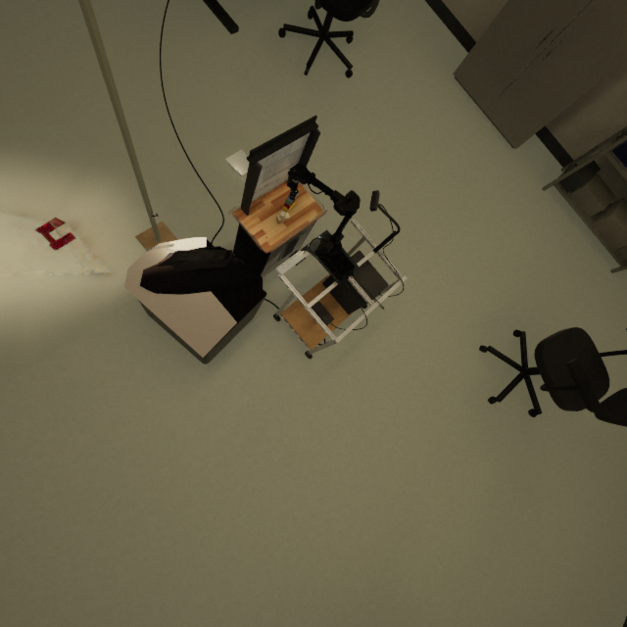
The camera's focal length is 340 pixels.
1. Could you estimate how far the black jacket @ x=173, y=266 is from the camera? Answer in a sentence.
The black jacket @ x=173, y=266 appears at a camera distance of 1.46 meters.
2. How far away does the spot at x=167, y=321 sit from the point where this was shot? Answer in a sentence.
The spot at x=167, y=321 has a depth from the camera of 1.43 meters.
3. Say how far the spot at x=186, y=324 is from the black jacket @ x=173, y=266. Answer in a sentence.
distance from the spot at x=186, y=324 to the black jacket @ x=173, y=266 is roughly 0.26 meters
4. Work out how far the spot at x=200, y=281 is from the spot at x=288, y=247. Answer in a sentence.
Between the spot at x=200, y=281 and the spot at x=288, y=247, the distance is 0.55 meters.
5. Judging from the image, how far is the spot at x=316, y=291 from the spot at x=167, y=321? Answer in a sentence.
The distance from the spot at x=316, y=291 to the spot at x=167, y=321 is 0.89 meters.
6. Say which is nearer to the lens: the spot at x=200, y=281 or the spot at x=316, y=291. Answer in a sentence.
The spot at x=200, y=281 and the spot at x=316, y=291 differ in depth, and the closer of them is the spot at x=200, y=281.
